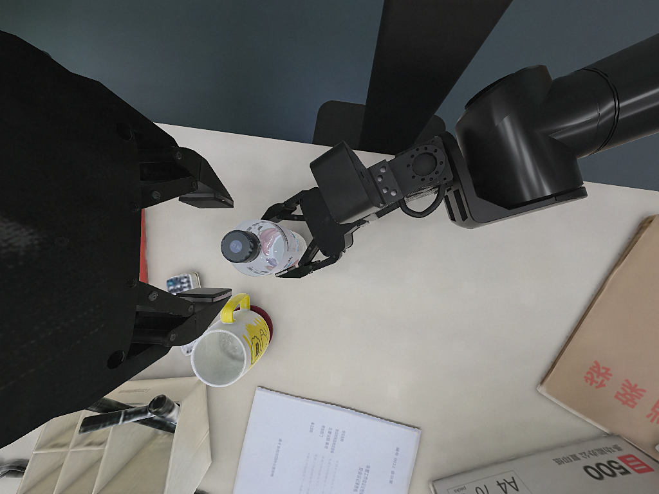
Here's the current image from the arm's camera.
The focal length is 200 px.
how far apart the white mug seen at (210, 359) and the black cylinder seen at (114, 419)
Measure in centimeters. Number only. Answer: 14.0
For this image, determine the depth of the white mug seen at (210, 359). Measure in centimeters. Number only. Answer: 32.1
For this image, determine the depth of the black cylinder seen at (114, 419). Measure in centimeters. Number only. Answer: 28.8
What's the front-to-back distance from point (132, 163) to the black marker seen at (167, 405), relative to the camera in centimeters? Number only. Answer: 22.9
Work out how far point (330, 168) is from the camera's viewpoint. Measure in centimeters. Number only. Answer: 12.9
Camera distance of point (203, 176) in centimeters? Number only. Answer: 11.6
